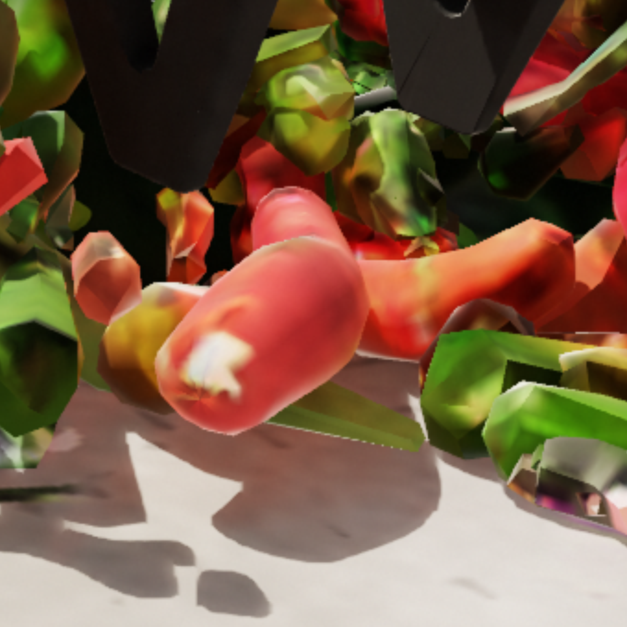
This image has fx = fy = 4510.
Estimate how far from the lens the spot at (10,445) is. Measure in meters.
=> I'd say 0.743 m.
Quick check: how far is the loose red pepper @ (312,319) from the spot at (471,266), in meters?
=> 0.061 m
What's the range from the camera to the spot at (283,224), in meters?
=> About 0.786 m.
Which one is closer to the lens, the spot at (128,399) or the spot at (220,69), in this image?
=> That would be the spot at (220,69).
